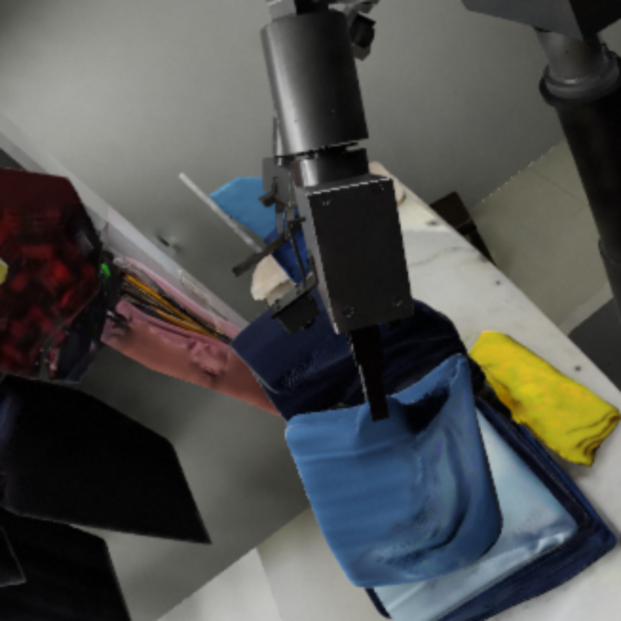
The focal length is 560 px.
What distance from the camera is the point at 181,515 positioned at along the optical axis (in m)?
1.634

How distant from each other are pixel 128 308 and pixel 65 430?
502 mm

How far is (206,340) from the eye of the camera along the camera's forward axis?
1325 millimetres

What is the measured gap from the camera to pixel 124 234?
1.421m

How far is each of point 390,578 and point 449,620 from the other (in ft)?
0.672

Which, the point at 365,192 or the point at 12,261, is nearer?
the point at 365,192

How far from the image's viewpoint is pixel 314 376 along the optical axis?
0.617 meters

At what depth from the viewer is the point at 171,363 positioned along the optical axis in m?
1.278

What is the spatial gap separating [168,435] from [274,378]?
1.412m

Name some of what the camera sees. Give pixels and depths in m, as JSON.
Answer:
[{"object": "yellow cloth", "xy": [557, 395], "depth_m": 0.694}, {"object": "blue folded jeans", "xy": [392, 468], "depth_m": 0.405}]

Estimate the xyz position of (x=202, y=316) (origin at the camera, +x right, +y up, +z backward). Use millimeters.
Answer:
(-288, -11, -1478)

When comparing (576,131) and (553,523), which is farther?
(576,131)

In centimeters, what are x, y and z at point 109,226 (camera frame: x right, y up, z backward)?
(-51.1, 22.2, -136.3)

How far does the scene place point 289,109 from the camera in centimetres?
30.8

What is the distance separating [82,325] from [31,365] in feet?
0.493

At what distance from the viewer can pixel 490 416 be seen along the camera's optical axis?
1.976 ft

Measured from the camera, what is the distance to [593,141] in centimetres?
89.1

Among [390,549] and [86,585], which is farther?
[86,585]
